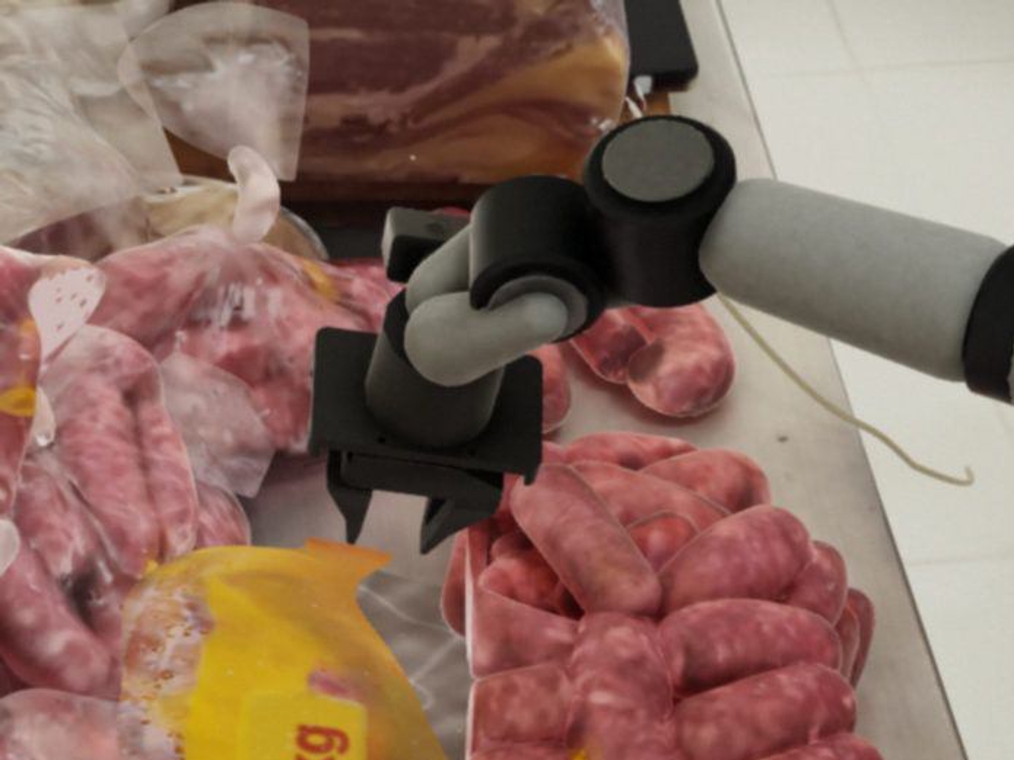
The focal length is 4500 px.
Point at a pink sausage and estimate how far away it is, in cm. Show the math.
Pixel: (593, 546)
Edge pixels: (555, 571), (620, 522)
Span in pixels = √((620 − 555)² + (571 − 522)²) = 81 px
True span ≈ 3.9 cm
Distance = focal length × true span / span in pixels = 4500 × 3.9 / 81 = 216.7 cm
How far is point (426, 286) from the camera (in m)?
1.923
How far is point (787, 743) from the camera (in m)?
2.027
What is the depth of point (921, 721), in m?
2.181
